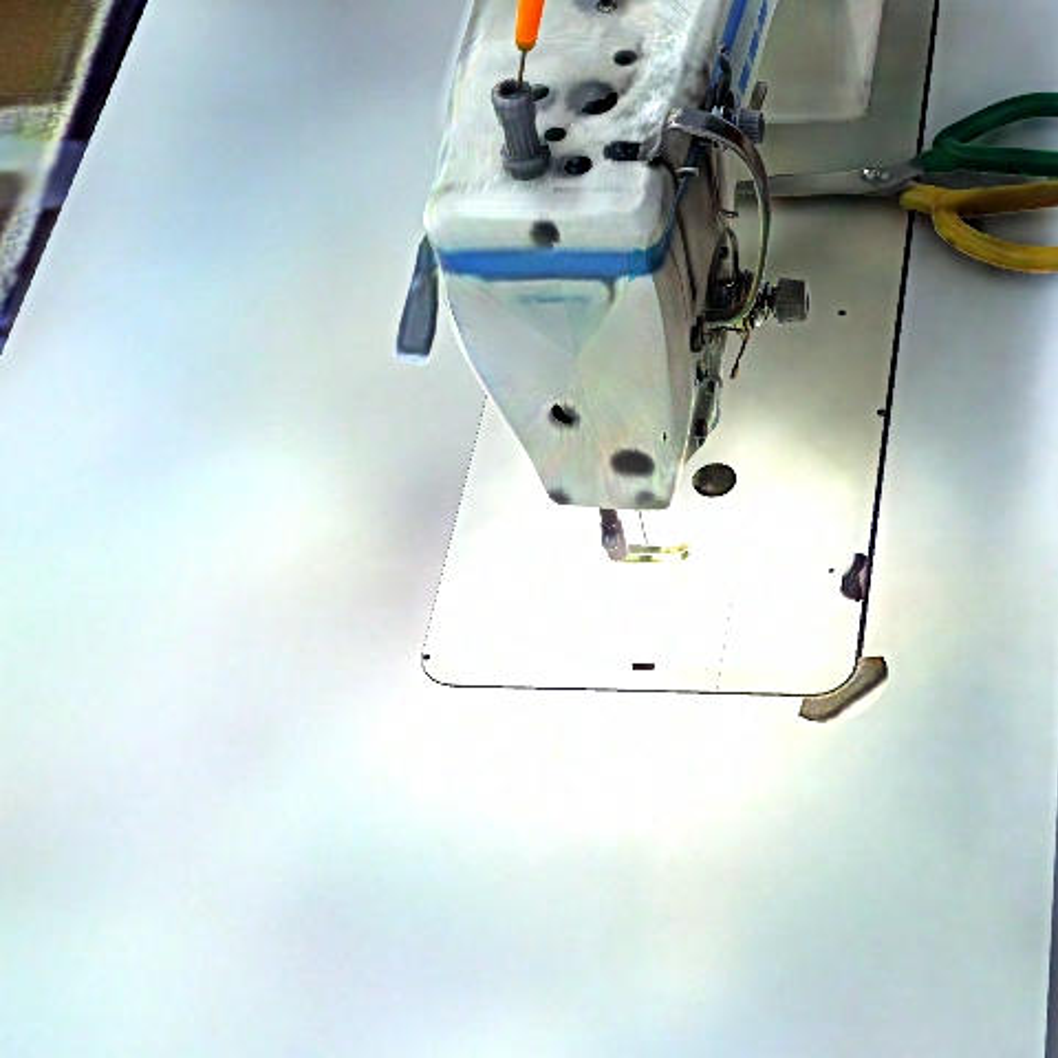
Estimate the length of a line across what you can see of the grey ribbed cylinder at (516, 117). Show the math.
True size ≈ 3.7 cm
Opposite edges: (507, 79), (532, 180)
Size in pixels = √((532 - 507)² + (180 - 79)²) = 104 px
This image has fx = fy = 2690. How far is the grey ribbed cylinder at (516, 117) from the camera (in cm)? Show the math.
Distance from the camera = focal length × true size / size in pixels = 2690 × 3.7 / 104 = 95.7 cm
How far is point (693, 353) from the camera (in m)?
1.000
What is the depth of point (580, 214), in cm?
93.1
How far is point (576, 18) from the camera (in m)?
0.999
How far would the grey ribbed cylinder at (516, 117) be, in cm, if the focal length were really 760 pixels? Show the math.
Distance from the camera = focal length × true size / size in pixels = 760 × 3.7 / 104 = 27.0 cm
